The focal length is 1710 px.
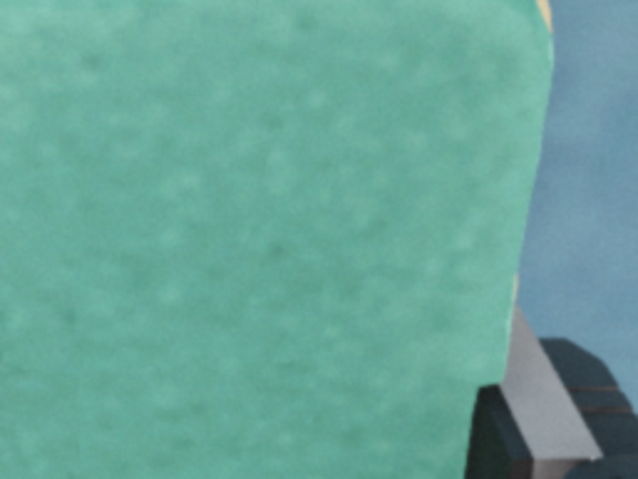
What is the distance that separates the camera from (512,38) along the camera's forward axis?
0.376 ft

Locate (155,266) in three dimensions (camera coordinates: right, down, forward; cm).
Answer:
(-1.2, 0.2, 12.4)

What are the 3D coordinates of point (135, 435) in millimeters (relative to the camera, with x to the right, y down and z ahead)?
(-15, 16, 135)

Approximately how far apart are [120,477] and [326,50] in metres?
0.043

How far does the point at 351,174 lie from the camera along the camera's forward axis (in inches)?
4.75

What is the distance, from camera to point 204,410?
13.3 cm

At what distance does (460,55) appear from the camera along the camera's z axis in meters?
0.115

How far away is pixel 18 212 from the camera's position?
0.120m

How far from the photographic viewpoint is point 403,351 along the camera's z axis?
0.131m

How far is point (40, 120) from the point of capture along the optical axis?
116 millimetres

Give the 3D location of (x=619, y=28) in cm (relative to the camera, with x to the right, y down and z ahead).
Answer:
(3.7, -2.6, 21.6)

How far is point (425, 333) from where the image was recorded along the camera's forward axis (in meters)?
0.131

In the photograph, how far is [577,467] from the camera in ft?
0.392
